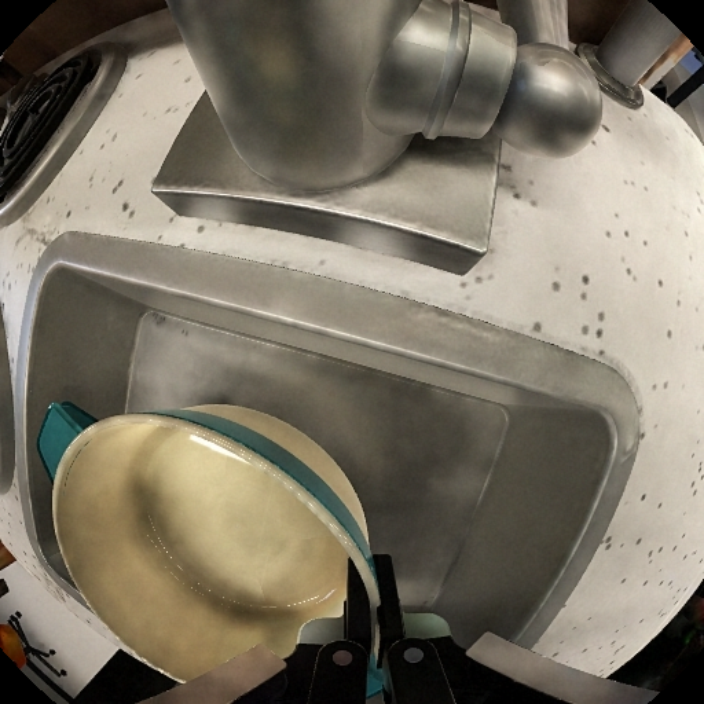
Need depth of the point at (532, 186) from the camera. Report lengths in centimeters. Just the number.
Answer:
8
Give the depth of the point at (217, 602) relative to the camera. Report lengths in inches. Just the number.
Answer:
5
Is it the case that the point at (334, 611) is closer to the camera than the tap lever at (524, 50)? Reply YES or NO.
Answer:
NO
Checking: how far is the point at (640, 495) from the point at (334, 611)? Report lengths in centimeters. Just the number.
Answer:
14
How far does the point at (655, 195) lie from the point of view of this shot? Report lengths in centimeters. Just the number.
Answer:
8
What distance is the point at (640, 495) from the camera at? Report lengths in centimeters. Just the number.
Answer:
8
